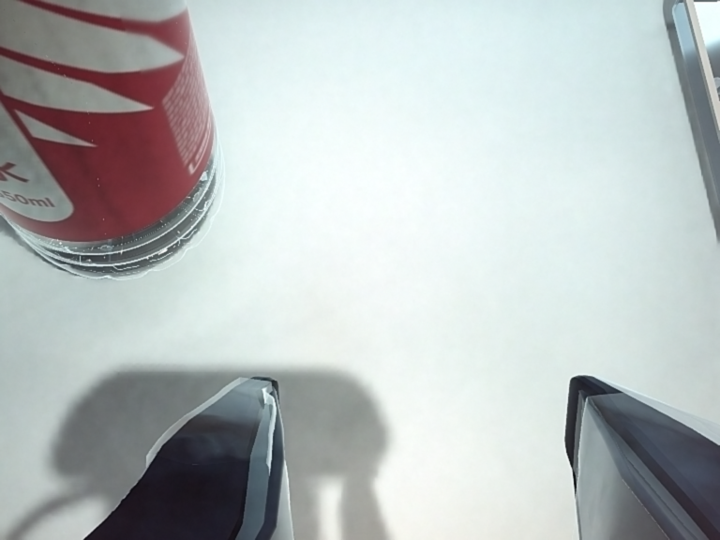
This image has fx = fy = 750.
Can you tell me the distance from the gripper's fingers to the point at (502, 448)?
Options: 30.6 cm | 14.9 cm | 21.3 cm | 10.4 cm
14.9 cm
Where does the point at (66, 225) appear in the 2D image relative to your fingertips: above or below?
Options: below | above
above
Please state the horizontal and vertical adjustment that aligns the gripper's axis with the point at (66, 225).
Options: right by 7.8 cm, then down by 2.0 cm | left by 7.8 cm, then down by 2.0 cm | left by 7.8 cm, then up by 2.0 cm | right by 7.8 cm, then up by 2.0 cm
left by 7.8 cm, then down by 2.0 cm
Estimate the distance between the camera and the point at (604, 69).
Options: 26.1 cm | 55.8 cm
26.1 cm
